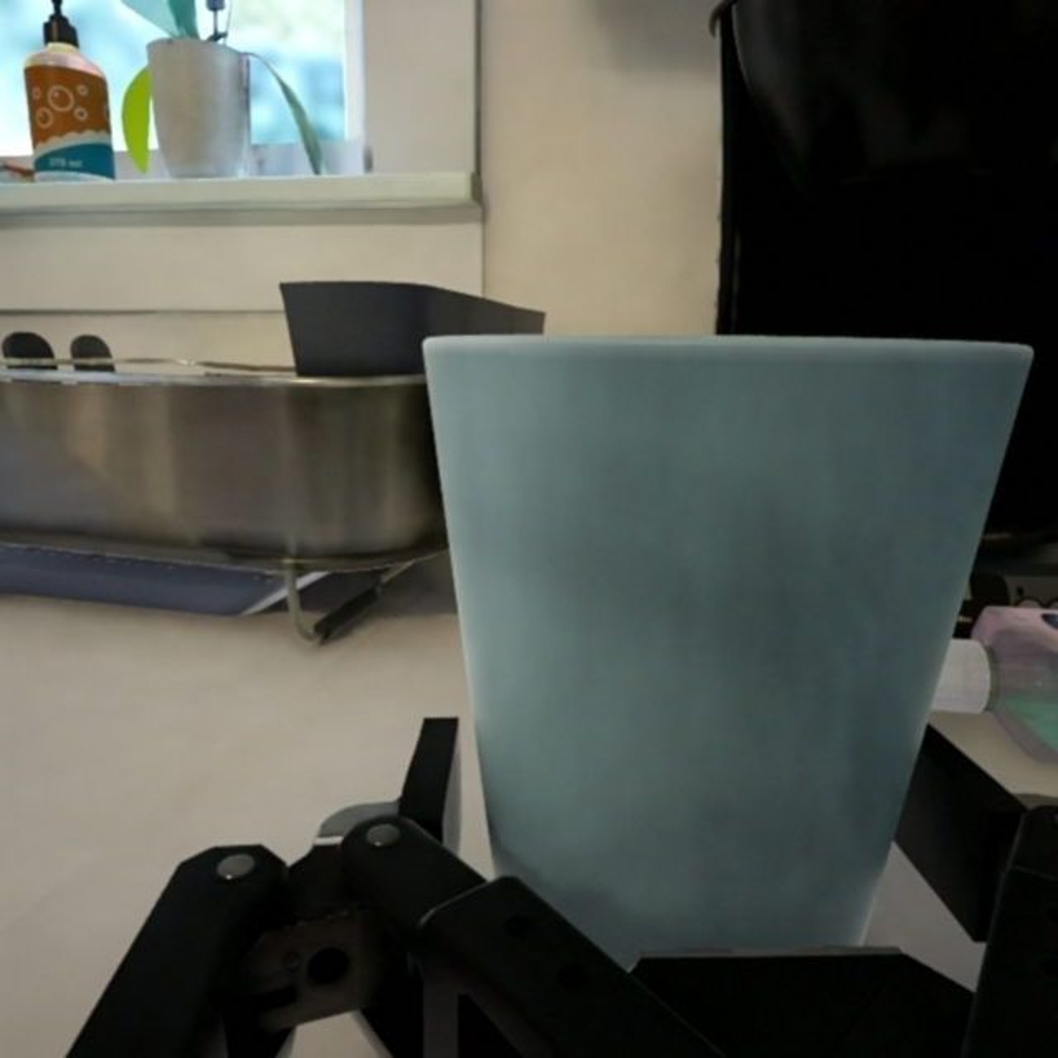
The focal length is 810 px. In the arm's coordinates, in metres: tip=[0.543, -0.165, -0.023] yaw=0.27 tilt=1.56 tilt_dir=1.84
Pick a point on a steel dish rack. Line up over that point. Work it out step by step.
Steel dish rack: at (263, 476)
Spot straight below the gripper: (648, 931)
Offset right in the image ≈ -0.134 m
Offset up in the image ≈ 0.174 m
Image right, in the arm's axes = (cos(yaw), sin(yaw)) = (cos(0.27), sin(0.27)) = (0.964, 0.267)
Image up, in the arm's axes = (-sin(yaw), cos(yaw)) = (-0.267, 0.964)
Move = offset right × image right + offset up × image up = -0.134 × (0.964, 0.267) + 0.174 × (-0.267, 0.964) = (-0.176, 0.132) m
Goal = tip + move = (0.543, -0.165) + (-0.176, 0.132) = (0.367, -0.033) m
Distance to move = √((-0.176)² + 0.132²) = 0.220 m
Lined up before the move (within 0.02 m)? 0.220 ≥ 0.02, so no
